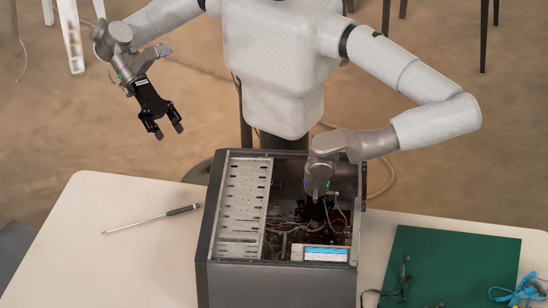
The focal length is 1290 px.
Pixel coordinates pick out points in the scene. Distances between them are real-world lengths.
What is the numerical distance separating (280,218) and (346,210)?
168mm

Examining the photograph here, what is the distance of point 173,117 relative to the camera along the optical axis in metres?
2.97

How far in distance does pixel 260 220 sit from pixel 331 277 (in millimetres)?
238

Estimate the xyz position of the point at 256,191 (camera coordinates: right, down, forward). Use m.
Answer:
(-0.041, 0.087, 3.007)

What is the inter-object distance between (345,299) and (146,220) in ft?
1.98

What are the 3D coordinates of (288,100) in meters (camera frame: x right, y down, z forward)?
(0.036, -0.130, 3.142)

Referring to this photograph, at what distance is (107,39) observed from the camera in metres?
2.98

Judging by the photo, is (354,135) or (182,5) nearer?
(354,135)

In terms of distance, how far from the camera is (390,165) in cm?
451.4

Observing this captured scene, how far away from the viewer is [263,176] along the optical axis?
3161 mm

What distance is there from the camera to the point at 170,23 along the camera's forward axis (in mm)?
3224

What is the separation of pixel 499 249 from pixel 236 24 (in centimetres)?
82.5

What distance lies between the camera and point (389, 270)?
9.900ft

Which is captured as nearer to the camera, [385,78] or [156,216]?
[385,78]

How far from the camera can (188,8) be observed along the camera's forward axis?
125.51 inches

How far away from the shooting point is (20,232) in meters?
3.61
